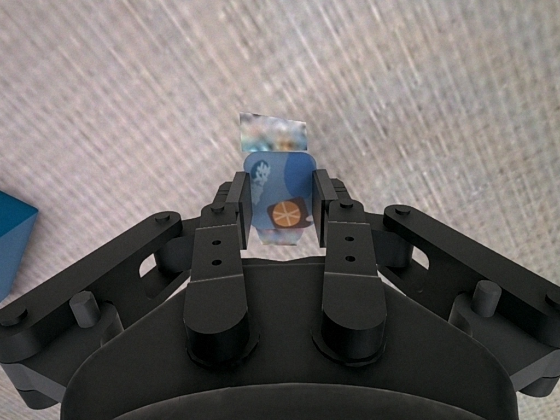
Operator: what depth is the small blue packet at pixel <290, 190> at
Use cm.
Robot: about 15.2 centimeters
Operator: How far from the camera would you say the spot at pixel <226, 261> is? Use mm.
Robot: about 78 millimeters
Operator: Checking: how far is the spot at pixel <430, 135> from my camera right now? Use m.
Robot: about 0.206 meters
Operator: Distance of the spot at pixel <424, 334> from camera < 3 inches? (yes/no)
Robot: yes
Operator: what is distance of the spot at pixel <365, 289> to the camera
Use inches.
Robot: about 2.5 inches
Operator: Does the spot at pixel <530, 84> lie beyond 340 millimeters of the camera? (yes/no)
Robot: no
